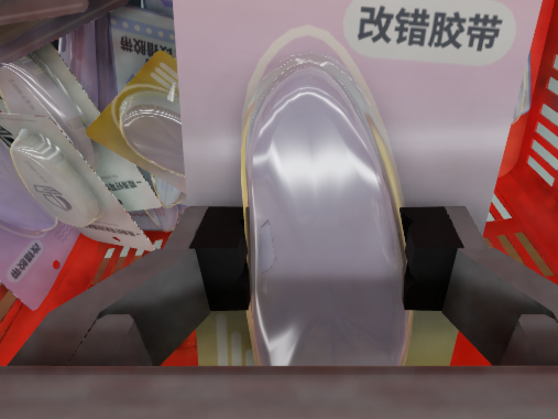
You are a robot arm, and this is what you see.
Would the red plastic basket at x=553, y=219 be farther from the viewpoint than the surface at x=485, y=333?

Yes

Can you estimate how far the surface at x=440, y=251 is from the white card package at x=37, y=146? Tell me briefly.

About 24.2 cm.

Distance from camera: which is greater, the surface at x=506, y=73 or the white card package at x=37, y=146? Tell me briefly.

The white card package at x=37, y=146 is further.

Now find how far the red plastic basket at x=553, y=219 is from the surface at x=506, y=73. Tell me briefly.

Close to 24.2 cm.

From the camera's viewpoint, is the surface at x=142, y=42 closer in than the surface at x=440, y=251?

No

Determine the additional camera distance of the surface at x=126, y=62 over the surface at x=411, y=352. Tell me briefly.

It's 11.8 cm deeper.

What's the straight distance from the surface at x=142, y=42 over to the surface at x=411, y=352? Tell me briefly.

Around 20.4 cm, point to point.

